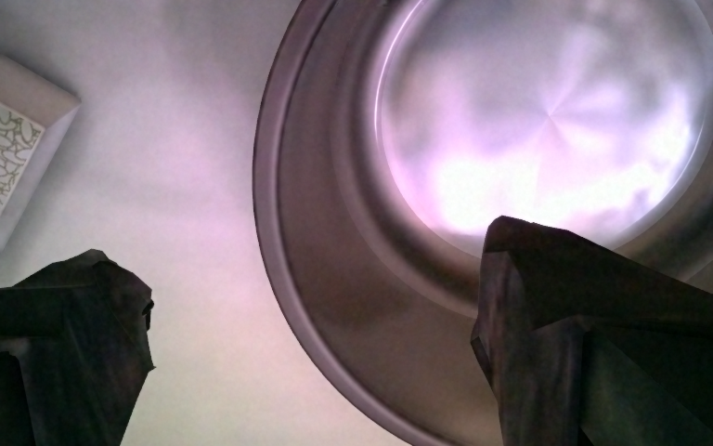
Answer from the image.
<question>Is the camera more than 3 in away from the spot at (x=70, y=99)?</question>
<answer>yes</answer>
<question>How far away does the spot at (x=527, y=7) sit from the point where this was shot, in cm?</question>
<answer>16.6 cm</answer>
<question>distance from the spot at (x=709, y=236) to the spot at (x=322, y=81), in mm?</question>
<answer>98 mm</answer>
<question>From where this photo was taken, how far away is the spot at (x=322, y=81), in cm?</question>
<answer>15.5 cm</answer>
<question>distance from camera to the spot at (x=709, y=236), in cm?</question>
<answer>18.0 cm</answer>
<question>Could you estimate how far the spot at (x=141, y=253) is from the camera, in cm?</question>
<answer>19.2 cm</answer>
